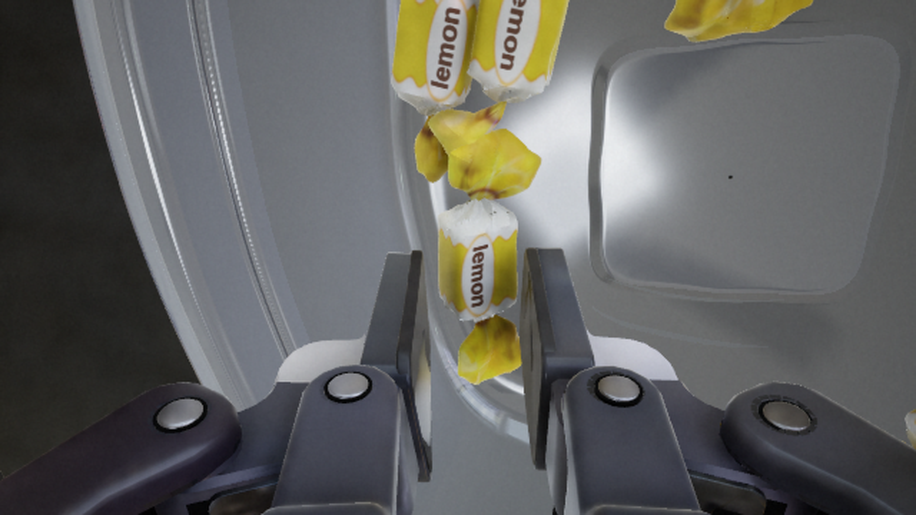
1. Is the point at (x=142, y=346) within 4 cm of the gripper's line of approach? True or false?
False.
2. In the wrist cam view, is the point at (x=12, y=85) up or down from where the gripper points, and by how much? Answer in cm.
Up: 3.0 cm.
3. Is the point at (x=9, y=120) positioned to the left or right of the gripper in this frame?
Left.
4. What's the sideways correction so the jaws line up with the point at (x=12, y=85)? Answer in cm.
Left: 11.6 cm.
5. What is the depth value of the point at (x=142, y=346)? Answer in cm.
Approximately 18.5 cm.
